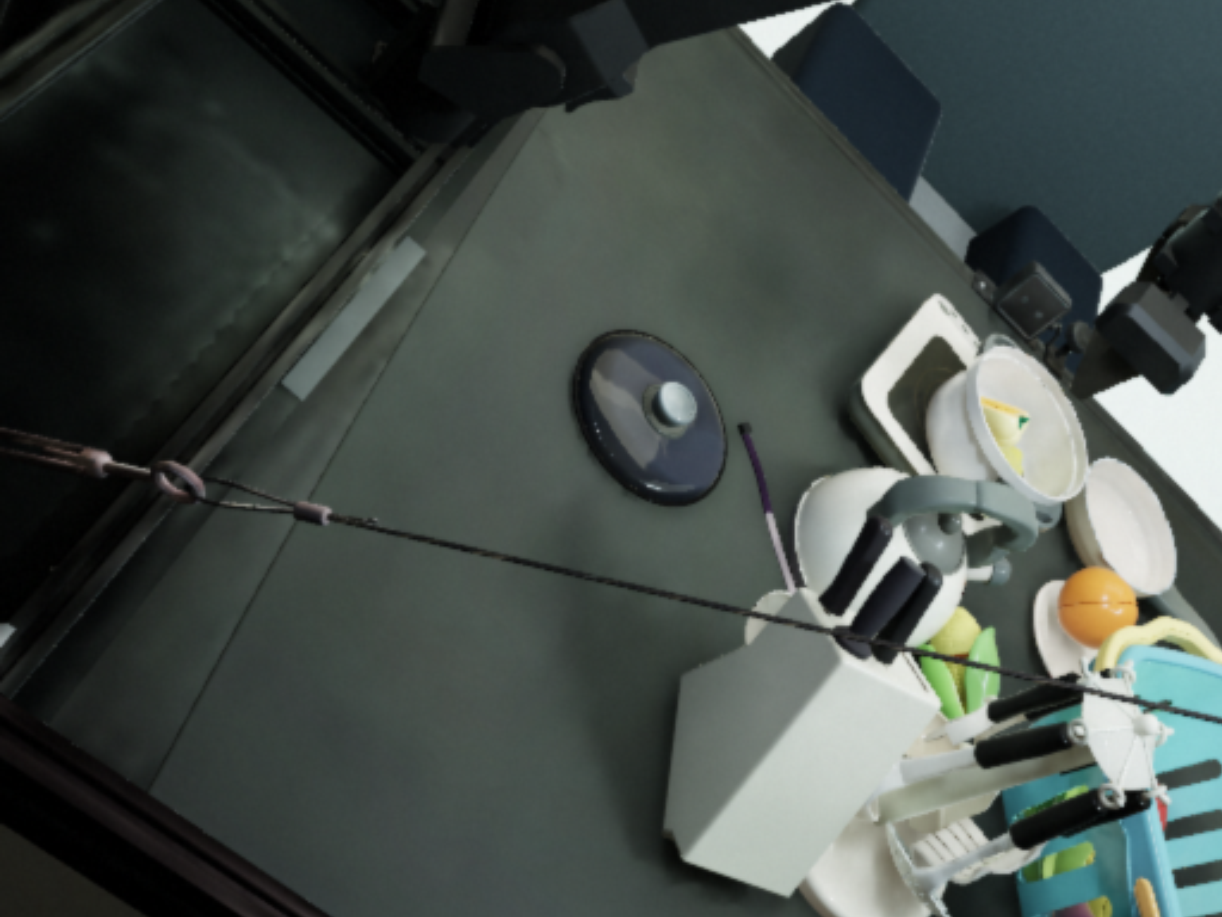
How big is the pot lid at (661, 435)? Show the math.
Actual span ≈ 11.6 cm
Edge pixels: (597, 338), (703, 498)
Span in pixels = √((703 - 597)² + (498 - 338)²) = 192 px
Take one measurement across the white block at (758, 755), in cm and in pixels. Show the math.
Actual span ≈ 13.6 cm
Edge pixels: (680, 853), (844, 649)
Span in pixels = √((844 - 680)² + (853 - 649)²) = 262 px
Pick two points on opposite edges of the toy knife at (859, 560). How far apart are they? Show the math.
Actual span ≈ 5.5 cm
Edge pixels: (829, 610), (885, 518)
Span in pixels = √((885 - 829)² + (610 - 518)²) = 108 px
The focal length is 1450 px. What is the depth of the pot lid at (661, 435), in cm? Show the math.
Distance = focal length · actual span / span in pixels = 1450 · 11.6 / 192 = 87.6 cm
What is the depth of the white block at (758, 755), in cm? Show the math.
Distance = focal length · actual span / span in pixels = 1450 · 13.6 / 262 = 75.3 cm
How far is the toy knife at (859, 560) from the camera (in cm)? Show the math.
Distance = focal length · actual span / span in pixels = 1450 · 5.5 / 108 = 73.8 cm
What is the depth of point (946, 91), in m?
1.63
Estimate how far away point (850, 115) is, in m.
1.44
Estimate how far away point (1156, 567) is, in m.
1.18
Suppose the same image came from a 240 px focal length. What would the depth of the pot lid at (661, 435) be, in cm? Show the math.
Distance = focal length · actual span / span in pixels = 240 · 11.6 / 192 = 14.5 cm
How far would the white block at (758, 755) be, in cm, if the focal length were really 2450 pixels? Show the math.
Distance = focal length · actual span / span in pixels = 2450 · 13.6 / 262 = 127.2 cm
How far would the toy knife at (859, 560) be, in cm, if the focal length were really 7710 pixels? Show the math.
Distance = focal length · actual span / span in pixels = 7710 · 5.5 / 108 = 392.6 cm
